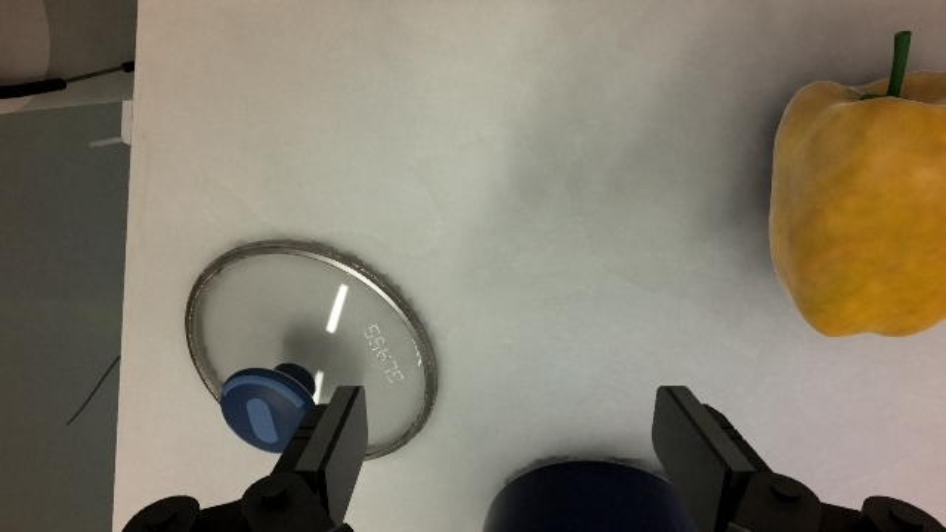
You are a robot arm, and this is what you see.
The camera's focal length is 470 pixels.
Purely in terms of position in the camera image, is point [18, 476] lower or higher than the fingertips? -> Lower.
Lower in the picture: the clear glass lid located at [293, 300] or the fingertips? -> The fingertips.
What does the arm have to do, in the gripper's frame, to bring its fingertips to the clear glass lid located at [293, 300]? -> Left by 0.115 m, down by 0.015 m, forward by 0.126 m.
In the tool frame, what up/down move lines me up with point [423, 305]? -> Down by 0.020 m.
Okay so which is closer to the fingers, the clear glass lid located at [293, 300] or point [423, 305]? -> Point [423, 305].
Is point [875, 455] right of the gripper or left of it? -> Right.
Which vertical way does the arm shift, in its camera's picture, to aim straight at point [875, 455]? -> Down.
